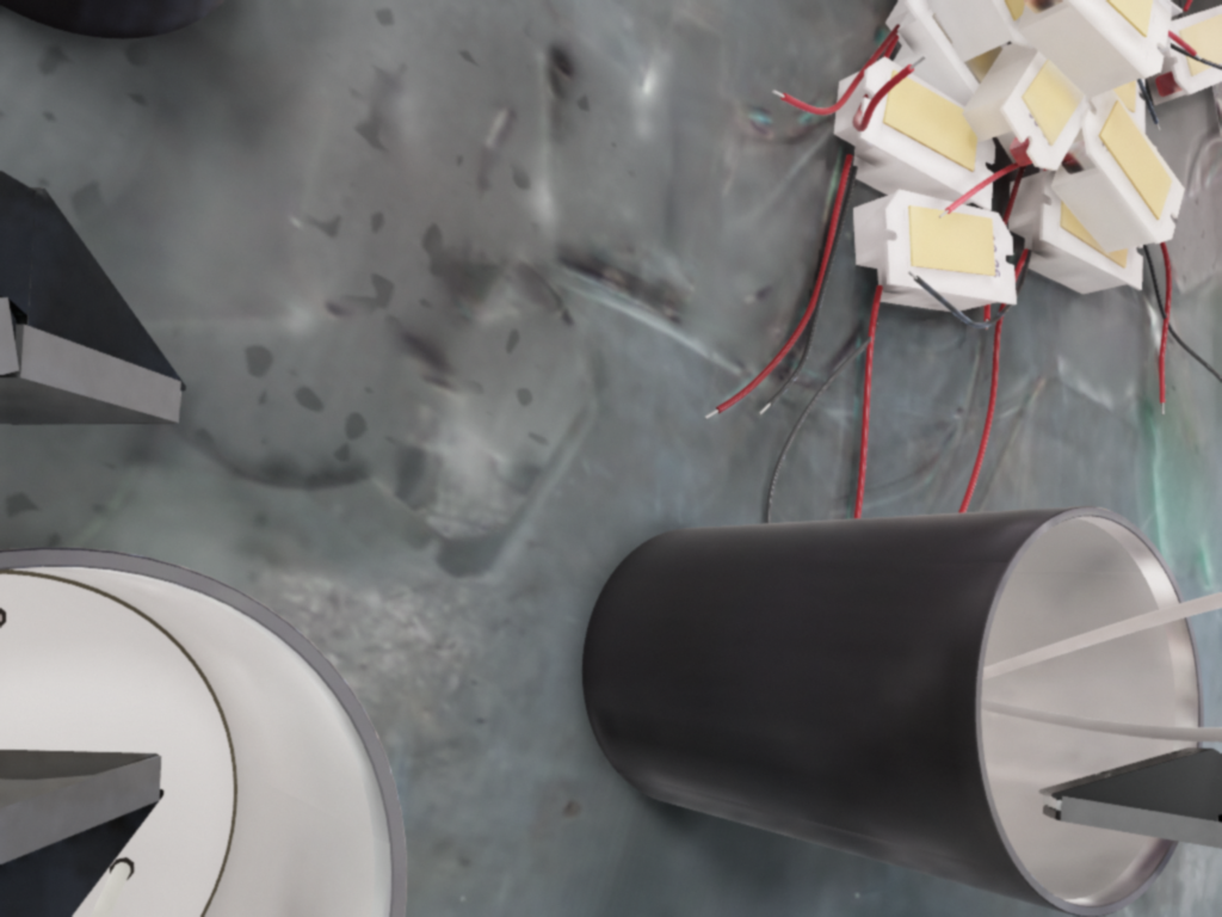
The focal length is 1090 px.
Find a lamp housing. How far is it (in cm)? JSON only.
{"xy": [868, 703], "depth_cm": 28.2}
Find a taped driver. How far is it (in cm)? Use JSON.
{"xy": [1032, 97], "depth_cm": 48.4}
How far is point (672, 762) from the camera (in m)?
0.358
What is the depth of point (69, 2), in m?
0.295
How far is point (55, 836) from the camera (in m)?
0.127
